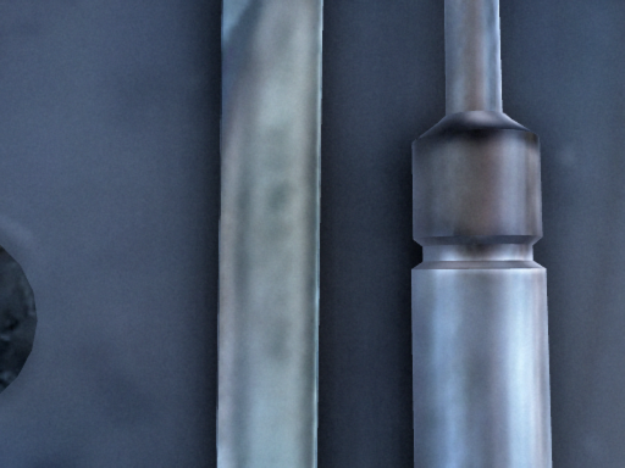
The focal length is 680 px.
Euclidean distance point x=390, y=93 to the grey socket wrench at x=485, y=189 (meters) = 0.024
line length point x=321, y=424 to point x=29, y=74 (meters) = 0.062
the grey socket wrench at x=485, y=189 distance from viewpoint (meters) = 0.077
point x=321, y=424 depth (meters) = 0.091
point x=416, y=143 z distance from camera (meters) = 0.083
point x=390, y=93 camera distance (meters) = 0.094
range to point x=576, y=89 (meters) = 0.095
